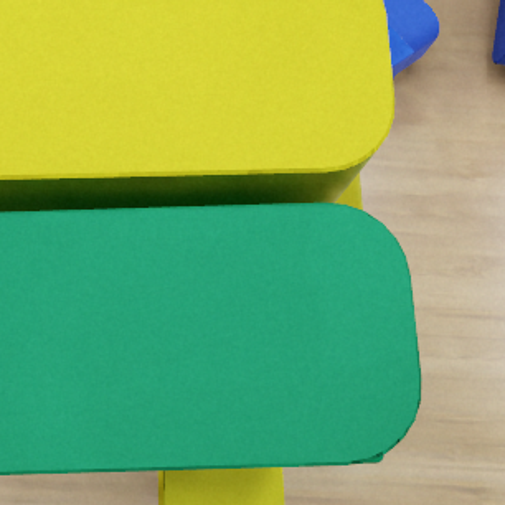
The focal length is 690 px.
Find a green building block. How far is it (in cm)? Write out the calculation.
Position in the image: (80, 383)
Edge pixels: (132, 208), (139, 471)
Size in the image = sqrt((139 - 132)**2 + (471 - 208)**2) = 263 px
Actual size ~ 2.8 cm
Distance from the camera = focal length * actual size / size in the image = 690 * 2.8 / 263 = 7.3 cm
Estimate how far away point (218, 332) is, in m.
0.073
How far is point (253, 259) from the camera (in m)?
0.074
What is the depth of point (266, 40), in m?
0.080
